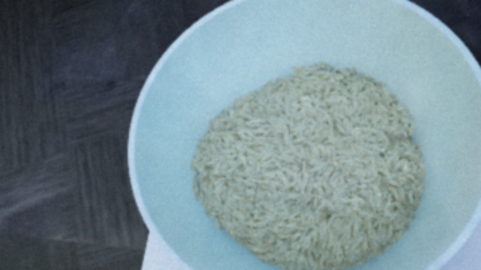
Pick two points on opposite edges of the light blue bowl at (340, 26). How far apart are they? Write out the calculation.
Actual span ≈ 15.1 cm
Edge pixels: (149, 230), (479, 65)
Span in the image = √((479 − 149)² + (230 − 65)²) = 369 px
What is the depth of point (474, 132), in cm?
19.5
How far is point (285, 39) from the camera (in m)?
0.250
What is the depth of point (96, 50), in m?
1.149
